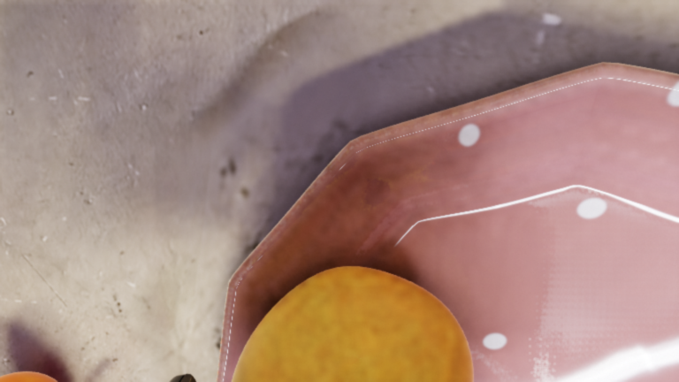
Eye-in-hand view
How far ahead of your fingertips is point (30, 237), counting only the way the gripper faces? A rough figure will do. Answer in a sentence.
For the fingertips to be even with point (30, 237), the arm must advance 3 in.
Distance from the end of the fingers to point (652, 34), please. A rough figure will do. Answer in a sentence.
Measured from the fingertips, point (652, 34) is 4 in away.
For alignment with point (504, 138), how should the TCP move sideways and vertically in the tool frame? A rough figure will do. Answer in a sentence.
The end effector points straight at point (504, 138) after shifting 1 in right and 2 in up.
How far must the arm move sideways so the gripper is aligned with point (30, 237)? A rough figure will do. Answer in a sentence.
Measured left/right from the fingertips, point (30, 237) sits 5 in left.
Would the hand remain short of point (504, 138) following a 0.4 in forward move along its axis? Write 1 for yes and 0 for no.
1
